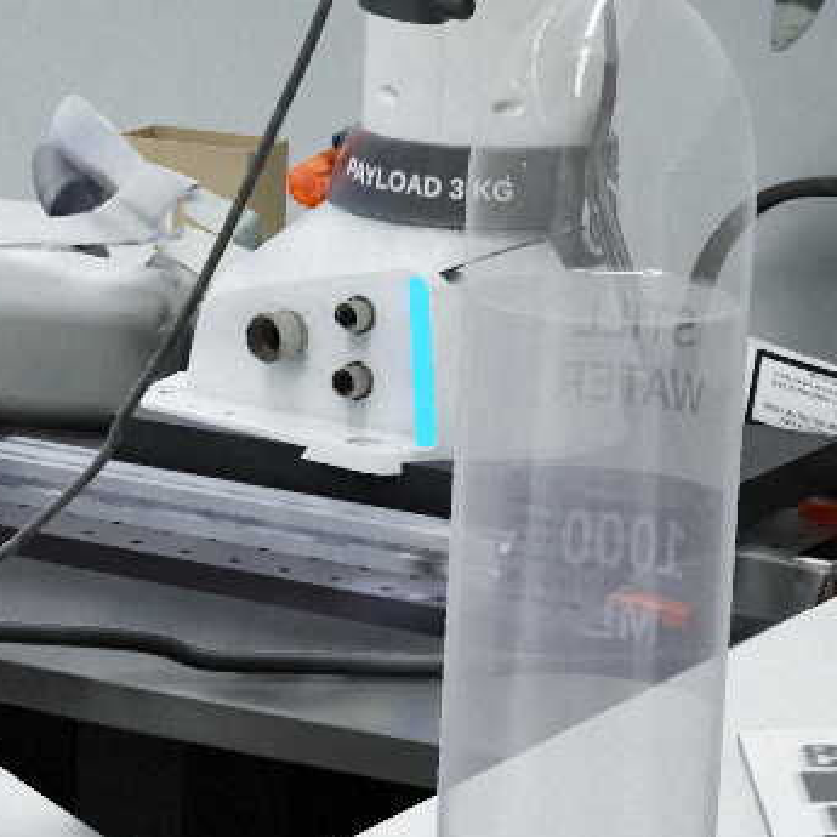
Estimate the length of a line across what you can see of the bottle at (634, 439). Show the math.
Actual size ≈ 7.1 cm
Opposite edges: (456, 431), (742, 445)
Size in the image = √((742 − 456)² + (445 − 431)²) = 286 px
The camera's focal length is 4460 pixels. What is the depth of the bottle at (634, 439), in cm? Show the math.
Depth = focal length × actual size ÷ size in the image = 4460 × 7.1 ÷ 286 = 110.7 cm
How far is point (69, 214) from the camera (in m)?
2.400
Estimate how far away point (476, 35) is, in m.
1.931
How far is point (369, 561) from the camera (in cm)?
193.1
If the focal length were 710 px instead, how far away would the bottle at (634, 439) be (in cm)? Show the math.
Depth = focal length × actual size ÷ size in the image = 710 × 7.1 ÷ 286 = 17.6 cm
